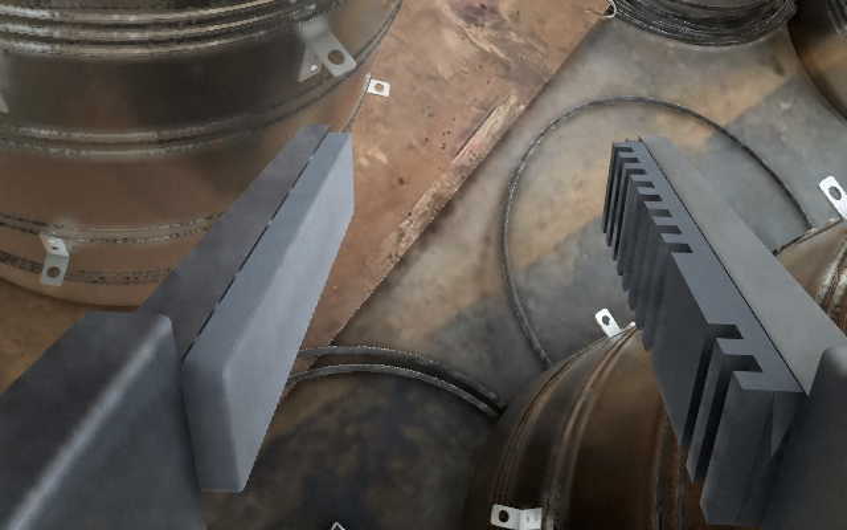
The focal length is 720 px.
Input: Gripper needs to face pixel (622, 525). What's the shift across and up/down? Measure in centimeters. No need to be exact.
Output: Right 9 centimeters / down 28 centimeters.
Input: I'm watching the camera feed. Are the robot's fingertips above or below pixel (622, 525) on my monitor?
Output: Above.
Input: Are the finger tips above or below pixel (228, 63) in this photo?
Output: Below.
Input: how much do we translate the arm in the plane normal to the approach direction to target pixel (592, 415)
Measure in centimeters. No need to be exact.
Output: Right 9 centimeters / down 28 centimeters.
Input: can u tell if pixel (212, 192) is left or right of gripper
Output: Left.
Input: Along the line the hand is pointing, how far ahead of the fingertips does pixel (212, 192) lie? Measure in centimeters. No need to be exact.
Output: 33 centimeters.
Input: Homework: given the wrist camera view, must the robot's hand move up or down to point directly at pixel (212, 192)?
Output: Down.
